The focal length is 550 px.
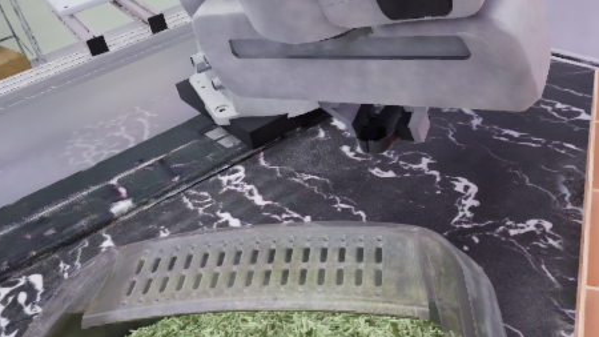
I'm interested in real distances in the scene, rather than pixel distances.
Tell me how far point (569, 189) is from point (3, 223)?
535mm

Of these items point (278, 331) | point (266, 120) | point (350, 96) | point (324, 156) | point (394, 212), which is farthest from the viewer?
point (266, 120)

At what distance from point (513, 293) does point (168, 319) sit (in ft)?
0.77

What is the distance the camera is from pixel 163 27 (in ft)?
3.35

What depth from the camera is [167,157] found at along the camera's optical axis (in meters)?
0.61

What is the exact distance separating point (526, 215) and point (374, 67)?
8.04 inches

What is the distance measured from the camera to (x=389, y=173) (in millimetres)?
503

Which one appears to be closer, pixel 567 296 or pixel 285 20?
pixel 285 20

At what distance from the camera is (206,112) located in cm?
66.8

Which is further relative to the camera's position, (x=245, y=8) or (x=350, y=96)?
(x=350, y=96)

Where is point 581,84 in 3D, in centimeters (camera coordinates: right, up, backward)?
(28.8, 8.6, -56.3)

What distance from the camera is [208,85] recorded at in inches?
27.30

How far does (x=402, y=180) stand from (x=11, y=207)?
0.41 metres

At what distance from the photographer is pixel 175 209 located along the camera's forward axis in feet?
1.73

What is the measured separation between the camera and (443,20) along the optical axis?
0.784 ft

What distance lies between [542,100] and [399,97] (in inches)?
12.22

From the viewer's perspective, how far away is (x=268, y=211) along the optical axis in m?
0.49

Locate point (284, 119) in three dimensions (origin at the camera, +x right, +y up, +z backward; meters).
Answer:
(-0.016, 0.053, -0.595)

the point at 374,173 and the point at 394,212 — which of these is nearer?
the point at 394,212

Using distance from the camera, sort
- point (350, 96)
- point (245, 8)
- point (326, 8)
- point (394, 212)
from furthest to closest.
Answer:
point (394, 212), point (350, 96), point (245, 8), point (326, 8)

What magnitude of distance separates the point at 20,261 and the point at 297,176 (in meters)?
0.26

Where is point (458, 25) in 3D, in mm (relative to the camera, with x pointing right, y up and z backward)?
(69, 61, -238)

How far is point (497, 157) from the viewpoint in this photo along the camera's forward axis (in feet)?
1.61
